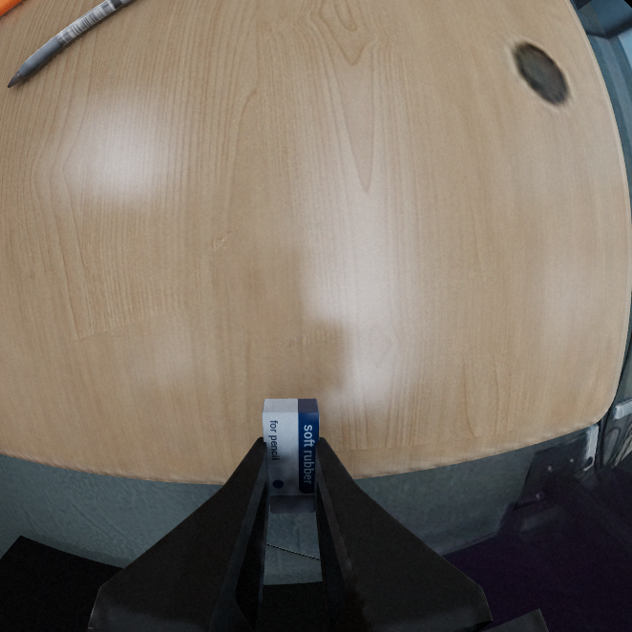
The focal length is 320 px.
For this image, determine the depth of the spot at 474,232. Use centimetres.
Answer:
14.5
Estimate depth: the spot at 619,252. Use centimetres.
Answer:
15.4
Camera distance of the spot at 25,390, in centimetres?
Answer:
14.2
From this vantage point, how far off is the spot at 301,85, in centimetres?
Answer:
12.8
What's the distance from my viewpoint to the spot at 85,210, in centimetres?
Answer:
13.0
